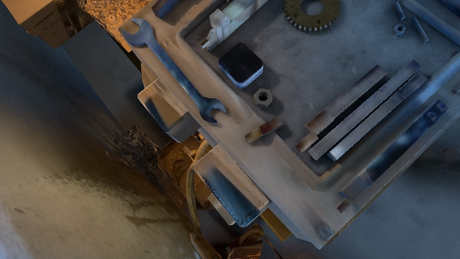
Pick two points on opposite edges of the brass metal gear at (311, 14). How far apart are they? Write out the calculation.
Real span ~ 7.5 cm
Edge pixels: (285, 14), (338, 14)
Apparent span = 338 - 285 = 53 px
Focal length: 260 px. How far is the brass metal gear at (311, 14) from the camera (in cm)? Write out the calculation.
Depth = focal length * real span / apparent span = 260 * 7.5 / 53 = 36.8 cm
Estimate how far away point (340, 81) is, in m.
0.346
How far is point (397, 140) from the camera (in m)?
0.303
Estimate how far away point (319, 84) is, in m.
0.347
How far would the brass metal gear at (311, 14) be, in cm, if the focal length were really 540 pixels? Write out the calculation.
Depth = focal length * real span / apparent span = 540 * 7.5 / 53 = 76.4 cm
